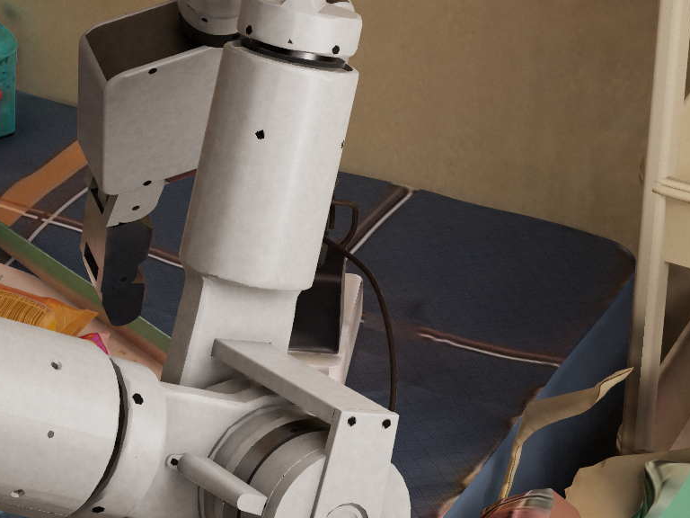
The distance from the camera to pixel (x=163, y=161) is two hundred four centimetres.
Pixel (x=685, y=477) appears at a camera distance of two hundred eighteen centimetres.
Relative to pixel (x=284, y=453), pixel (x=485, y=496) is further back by fifty-two centimetres.
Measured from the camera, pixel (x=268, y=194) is one hundred eighty-two centimetres away.
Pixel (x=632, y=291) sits two hundred forty-eight centimetres from the camera.
